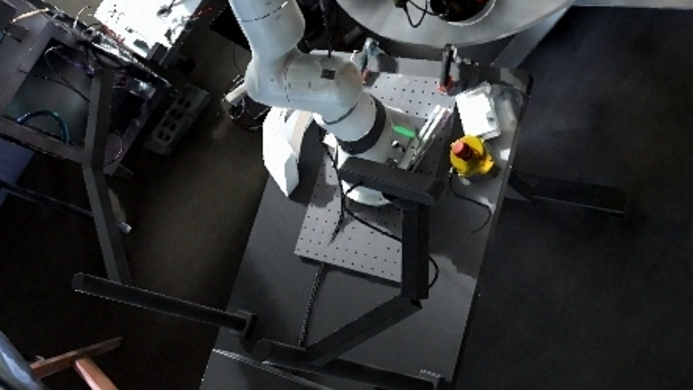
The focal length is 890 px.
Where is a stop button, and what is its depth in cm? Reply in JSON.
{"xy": [482, 166], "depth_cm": 180.6}
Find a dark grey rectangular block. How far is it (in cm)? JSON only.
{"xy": [172, 124], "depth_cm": 360.6}
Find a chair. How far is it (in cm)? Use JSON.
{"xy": [2, 364], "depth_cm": 241.3}
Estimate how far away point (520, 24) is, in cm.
207.0
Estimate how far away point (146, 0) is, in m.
3.788
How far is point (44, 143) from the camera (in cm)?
329.3
